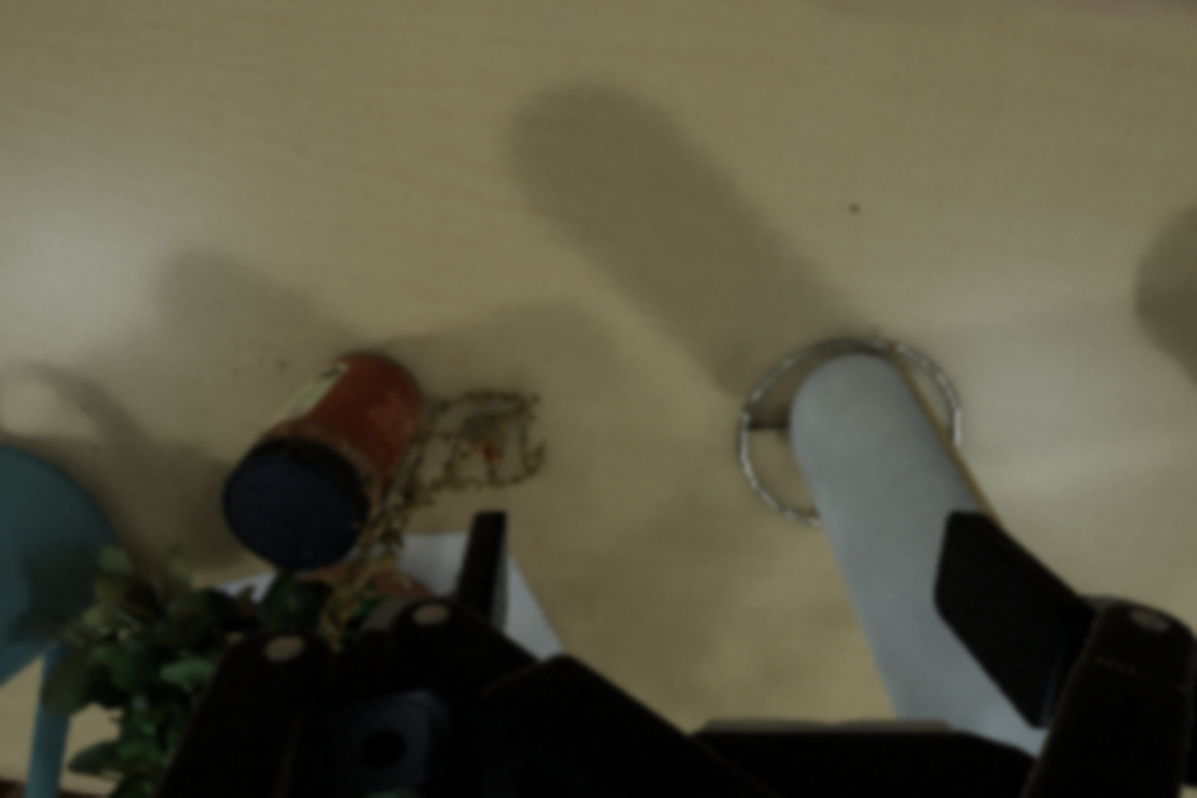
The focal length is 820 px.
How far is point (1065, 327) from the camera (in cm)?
46.7
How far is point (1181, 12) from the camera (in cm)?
39.3
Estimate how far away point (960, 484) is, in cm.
36.0
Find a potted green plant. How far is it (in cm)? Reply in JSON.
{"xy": [197, 628], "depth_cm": 43.5}
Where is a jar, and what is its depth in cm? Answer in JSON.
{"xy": [393, 404], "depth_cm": 48.2}
